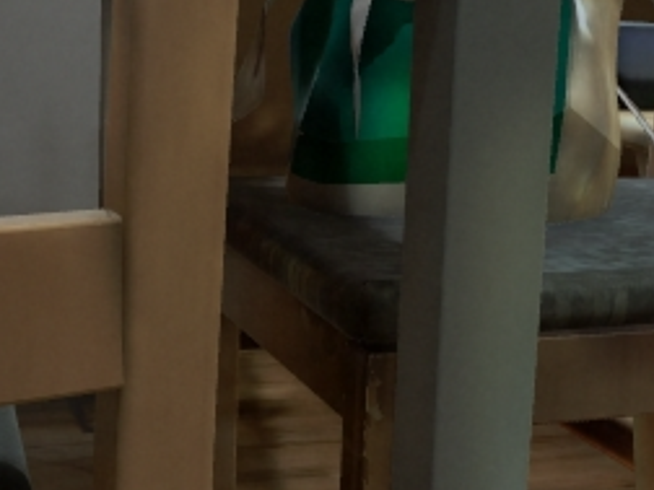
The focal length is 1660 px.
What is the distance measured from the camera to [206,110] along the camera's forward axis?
50.7 centimetres

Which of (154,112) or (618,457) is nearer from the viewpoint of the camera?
(154,112)

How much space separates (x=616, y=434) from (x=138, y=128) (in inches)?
67.98

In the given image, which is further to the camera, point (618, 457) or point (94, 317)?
point (618, 457)

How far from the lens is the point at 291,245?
1046 mm

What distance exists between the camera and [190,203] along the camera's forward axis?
1.686 ft

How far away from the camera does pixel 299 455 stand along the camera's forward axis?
2.134 meters

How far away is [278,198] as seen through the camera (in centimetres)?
121.9

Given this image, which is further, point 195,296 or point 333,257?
point 333,257

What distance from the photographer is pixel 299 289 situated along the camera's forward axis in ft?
3.296

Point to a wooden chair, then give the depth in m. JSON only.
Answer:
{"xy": [608, 343], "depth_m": 0.982}

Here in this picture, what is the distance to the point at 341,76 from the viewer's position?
1.162 meters

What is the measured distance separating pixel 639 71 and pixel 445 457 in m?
1.456

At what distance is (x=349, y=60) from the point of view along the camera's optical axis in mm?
1161

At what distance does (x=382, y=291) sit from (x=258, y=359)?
1.715 meters

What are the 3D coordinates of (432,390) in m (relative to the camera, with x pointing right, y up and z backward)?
(0.048, -0.066, -0.754)

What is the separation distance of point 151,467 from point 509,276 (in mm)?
266

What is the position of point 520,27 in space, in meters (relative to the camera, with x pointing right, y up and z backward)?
(0.085, 0.096, -0.730)
